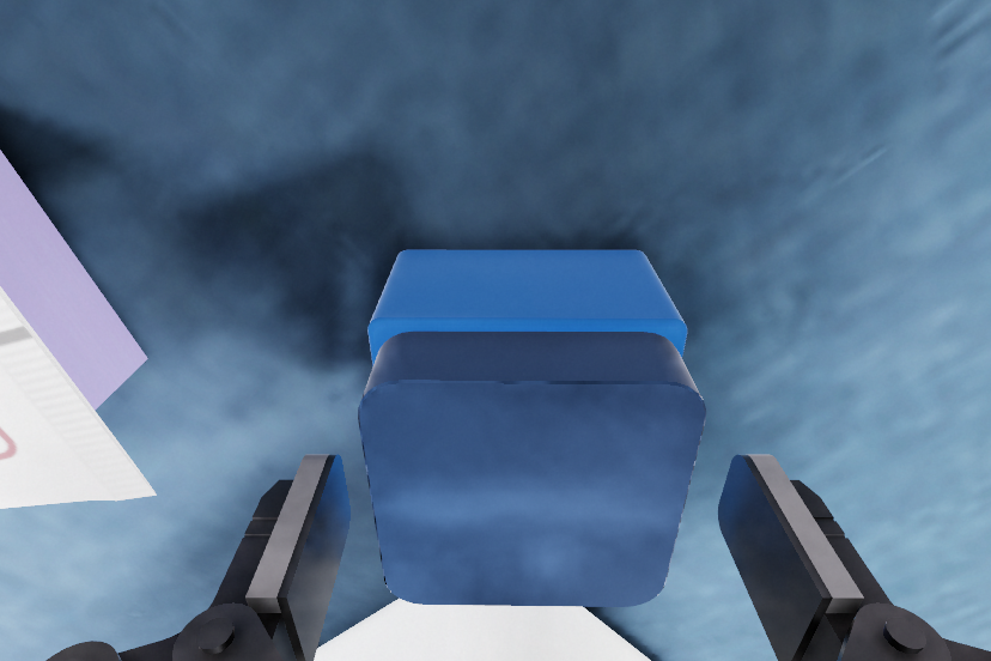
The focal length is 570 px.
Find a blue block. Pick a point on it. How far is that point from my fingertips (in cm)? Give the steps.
Where the fingertips would meet: pixel (533, 466), depth ≈ 13.3 cm
Blue block: pixel (508, 413), depth ≈ 9.9 cm
Forward = object depth - fingertip depth = 9.9 - 13.3 = -3.4 cm
Right of the fingertips ≈ -0.7 cm
Down from the fingertips ≈ -1.5 cm
Straight-line distance = sqrt(forward^2 + right^2 + down^2) = sqrt((-3.4)^2 + (-0.7)^2 + (-1.5)^2) = 3.8 cm
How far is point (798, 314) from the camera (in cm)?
15.0
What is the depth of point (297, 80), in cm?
12.3
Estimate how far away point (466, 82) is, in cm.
12.2
